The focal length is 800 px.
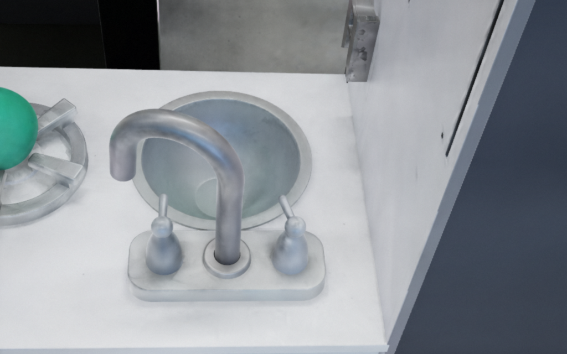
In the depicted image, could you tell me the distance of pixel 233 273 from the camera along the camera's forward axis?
0.627 meters

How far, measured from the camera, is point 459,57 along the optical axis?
44.4 cm

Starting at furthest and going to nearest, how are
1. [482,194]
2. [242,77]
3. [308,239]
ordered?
[242,77], [308,239], [482,194]

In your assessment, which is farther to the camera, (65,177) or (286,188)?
(286,188)

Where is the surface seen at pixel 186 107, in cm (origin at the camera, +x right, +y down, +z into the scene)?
(-9.3, -6.6, 76.5)

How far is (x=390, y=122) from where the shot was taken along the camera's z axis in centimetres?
61.4

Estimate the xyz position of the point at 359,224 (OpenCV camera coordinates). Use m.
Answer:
(0.066, 0.041, 0.693)

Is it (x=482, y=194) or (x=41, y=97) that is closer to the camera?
(x=482, y=194)

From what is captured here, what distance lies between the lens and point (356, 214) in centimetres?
70.0

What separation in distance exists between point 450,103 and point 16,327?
367 mm

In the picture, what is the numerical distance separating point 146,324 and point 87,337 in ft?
0.147

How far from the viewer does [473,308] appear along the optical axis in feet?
1.999

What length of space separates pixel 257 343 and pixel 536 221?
0.229 meters

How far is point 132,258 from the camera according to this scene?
0.635m

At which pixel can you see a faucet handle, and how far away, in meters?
[171,258], 0.615 meters

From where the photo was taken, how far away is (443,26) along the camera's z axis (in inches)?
18.68

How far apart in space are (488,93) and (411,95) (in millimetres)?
144

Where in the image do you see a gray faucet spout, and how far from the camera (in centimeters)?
(128, 131), 54.1 centimeters

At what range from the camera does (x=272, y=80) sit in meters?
0.797
